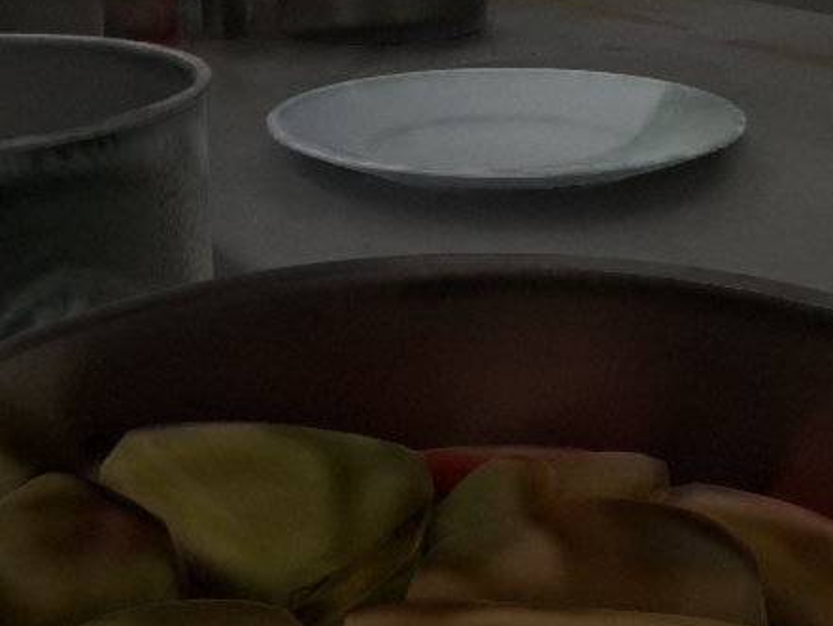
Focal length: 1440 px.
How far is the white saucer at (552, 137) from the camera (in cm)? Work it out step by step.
Real span ≈ 18.5 cm
Edge pixels: (268, 131), (743, 131)
Apparent span = 743 - 268 = 475 px
Distance from the camera = focal length × real span / apparent span = 1440 × 18.5 / 475 = 56.1 cm
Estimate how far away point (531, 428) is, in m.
0.19
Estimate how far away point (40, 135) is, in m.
0.24
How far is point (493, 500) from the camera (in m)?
0.14
